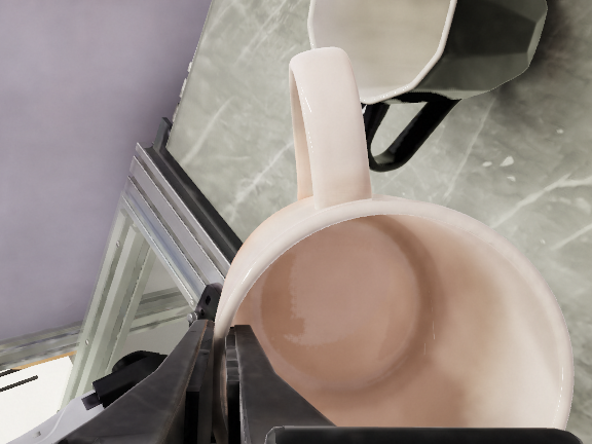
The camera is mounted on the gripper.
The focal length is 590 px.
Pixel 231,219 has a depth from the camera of 21.8 in.
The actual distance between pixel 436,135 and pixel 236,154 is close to 8.2 in.
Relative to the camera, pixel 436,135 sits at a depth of 15.2 in.
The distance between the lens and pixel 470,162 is 14.7 in.
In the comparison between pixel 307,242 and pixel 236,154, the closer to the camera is pixel 307,242.
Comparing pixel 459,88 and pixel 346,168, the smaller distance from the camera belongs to pixel 346,168.
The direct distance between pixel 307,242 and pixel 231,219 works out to 13.4 in.
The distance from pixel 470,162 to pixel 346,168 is 9.8 in.
